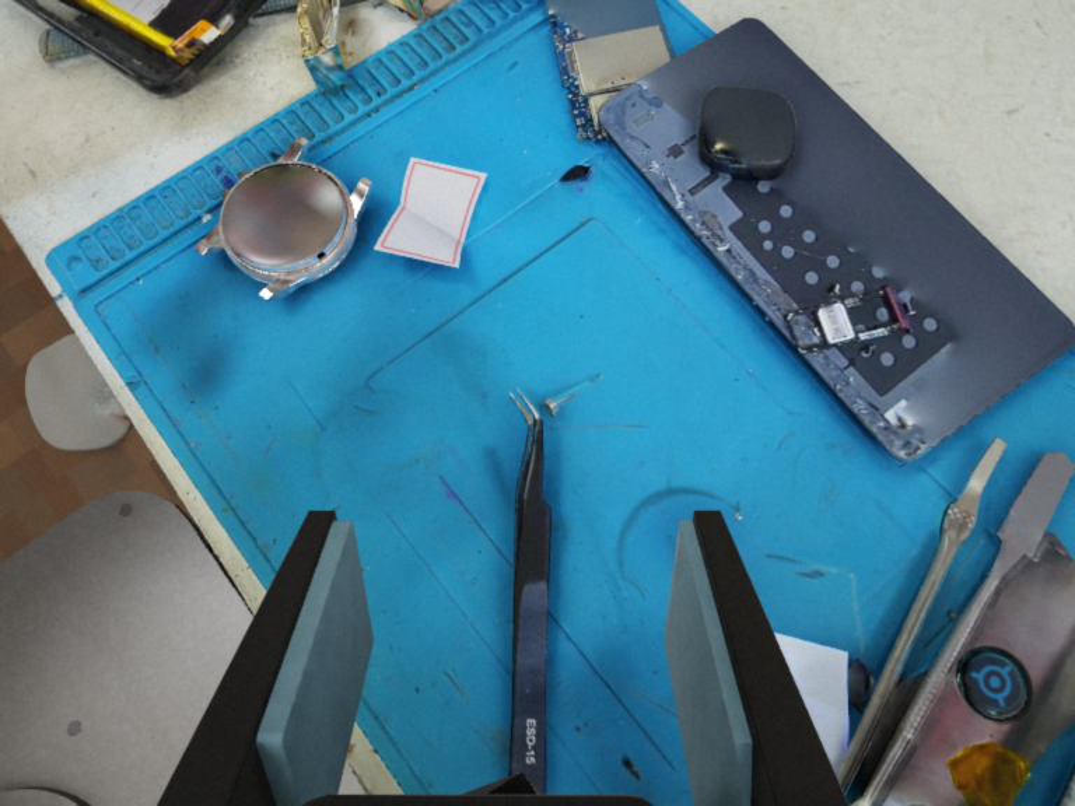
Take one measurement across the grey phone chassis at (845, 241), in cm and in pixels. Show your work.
Physical size ≈ 15.9 cm
Endpoints: (680, 54), (991, 405)
Size in pixels = √((991 - 680)² + (405 - 54)²) = 469 px
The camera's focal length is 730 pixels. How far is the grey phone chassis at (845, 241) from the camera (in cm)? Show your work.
Distance from the camera = focal length · physical size / size in pixels = 730 · 15.9 / 469 = 24.7 cm
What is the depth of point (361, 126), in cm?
26.4
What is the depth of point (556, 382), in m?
0.233
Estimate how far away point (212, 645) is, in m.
0.674
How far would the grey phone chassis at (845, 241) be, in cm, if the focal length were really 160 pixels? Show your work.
Distance from the camera = focal length · physical size / size in pixels = 160 · 15.9 / 469 = 5.4 cm
